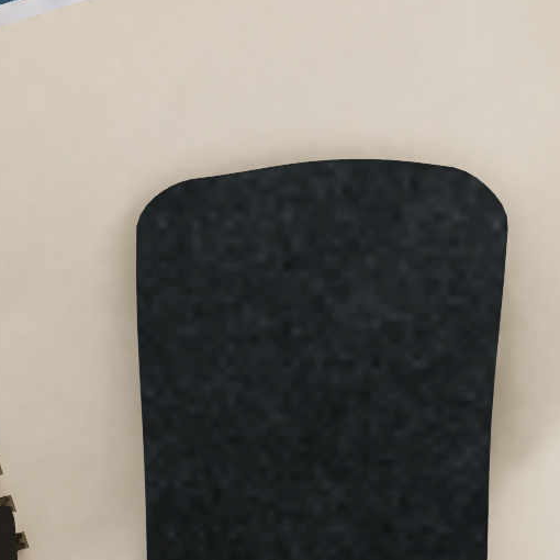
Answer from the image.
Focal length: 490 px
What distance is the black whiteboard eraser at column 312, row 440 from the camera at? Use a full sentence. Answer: In this image, the depth of the black whiteboard eraser at column 312, row 440 is roughly 7.4 cm.
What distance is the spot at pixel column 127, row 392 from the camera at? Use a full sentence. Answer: In this image, the depth of the spot at pixel column 127, row 392 is roughly 10.1 cm.
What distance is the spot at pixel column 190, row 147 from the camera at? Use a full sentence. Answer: In this image, the depth of the spot at pixel column 190, row 147 is roughly 9.6 cm.
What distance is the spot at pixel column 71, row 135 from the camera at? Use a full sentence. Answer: In this image, the depth of the spot at pixel column 71, row 135 is roughly 9.7 cm.
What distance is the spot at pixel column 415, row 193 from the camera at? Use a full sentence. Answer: In this image, the depth of the spot at pixel column 415, row 193 is roughly 7.0 cm.
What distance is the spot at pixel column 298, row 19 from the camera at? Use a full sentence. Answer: In this image, the depth of the spot at pixel column 298, row 19 is roughly 9.3 cm.
